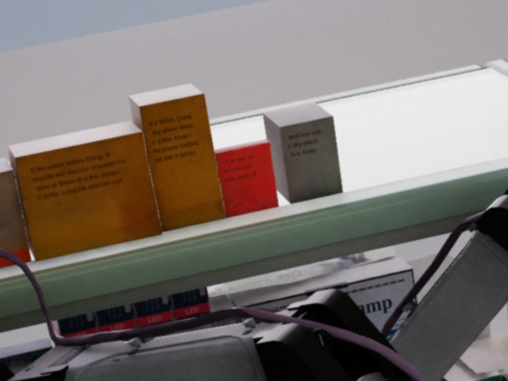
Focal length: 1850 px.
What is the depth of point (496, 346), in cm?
199.2
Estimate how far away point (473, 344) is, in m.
2.009
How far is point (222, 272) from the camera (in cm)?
154.7
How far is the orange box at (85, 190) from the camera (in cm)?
158.3
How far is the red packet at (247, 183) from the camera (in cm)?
158.2
